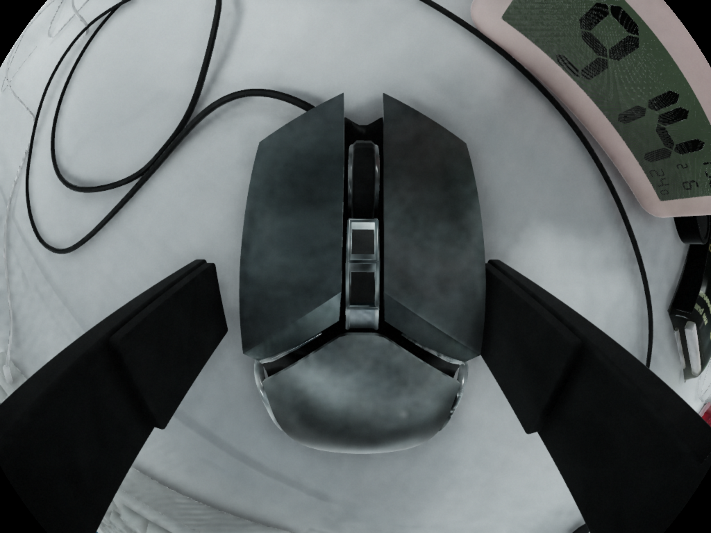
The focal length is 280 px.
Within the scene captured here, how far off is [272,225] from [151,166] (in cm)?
7.2

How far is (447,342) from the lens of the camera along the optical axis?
6.5 cm

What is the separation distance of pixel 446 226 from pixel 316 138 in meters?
0.040

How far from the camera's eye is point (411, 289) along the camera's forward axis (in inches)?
2.42

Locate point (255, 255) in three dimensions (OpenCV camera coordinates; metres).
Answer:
(-0.025, -0.003, 0.067)

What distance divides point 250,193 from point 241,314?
0.104 feet

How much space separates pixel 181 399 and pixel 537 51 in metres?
0.159

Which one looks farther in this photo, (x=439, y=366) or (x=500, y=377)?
(x=439, y=366)

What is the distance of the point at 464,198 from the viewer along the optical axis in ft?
0.223

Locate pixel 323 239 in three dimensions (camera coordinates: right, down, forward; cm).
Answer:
(-0.7, -0.6, 6.2)

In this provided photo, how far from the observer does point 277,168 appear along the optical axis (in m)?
0.069

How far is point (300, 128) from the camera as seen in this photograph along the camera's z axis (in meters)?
0.070

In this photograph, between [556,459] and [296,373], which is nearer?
[556,459]

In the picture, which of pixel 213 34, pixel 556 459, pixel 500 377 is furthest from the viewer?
pixel 213 34

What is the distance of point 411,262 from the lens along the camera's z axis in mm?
62

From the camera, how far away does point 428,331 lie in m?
0.063

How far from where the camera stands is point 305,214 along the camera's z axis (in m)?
0.064
